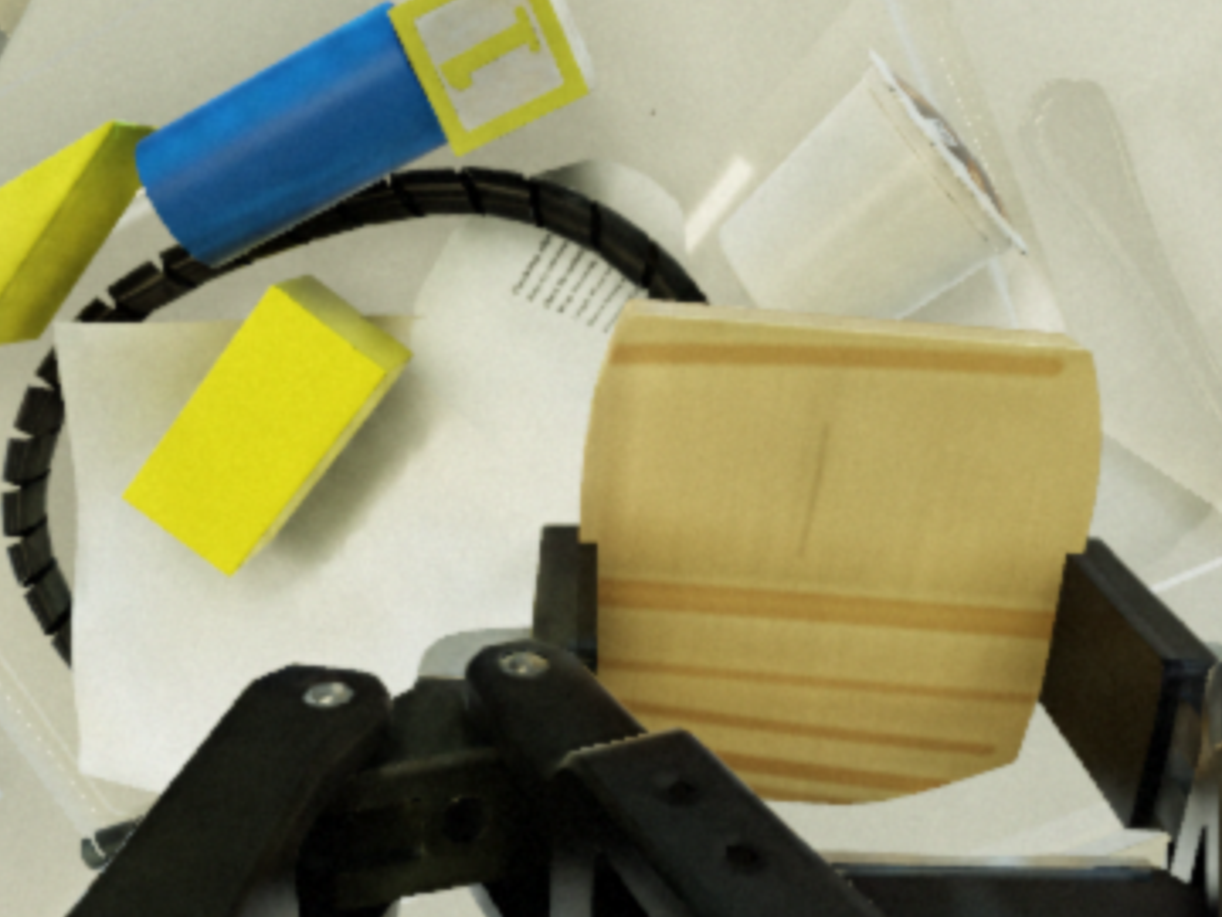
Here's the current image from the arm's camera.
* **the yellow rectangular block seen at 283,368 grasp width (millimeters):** 32
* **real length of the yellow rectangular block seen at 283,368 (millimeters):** 64
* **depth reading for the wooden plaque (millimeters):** 159
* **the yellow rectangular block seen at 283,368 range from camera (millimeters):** 260
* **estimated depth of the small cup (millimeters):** 227
